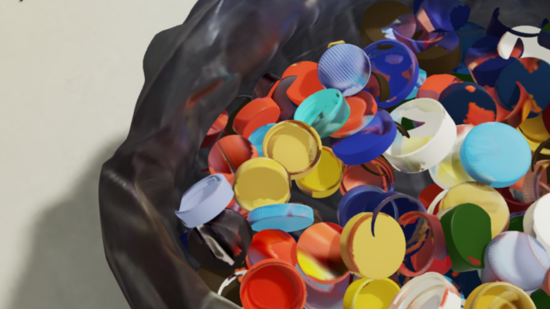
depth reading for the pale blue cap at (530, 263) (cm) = 22.2
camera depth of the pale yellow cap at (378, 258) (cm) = 23.1
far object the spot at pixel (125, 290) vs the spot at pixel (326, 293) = spot at pixel (326, 293)
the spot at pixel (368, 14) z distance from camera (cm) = 28.4
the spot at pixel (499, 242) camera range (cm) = 22.7
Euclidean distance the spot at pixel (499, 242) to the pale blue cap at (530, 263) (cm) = 1.4
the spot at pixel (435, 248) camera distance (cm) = 22.3
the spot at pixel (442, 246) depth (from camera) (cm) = 22.5
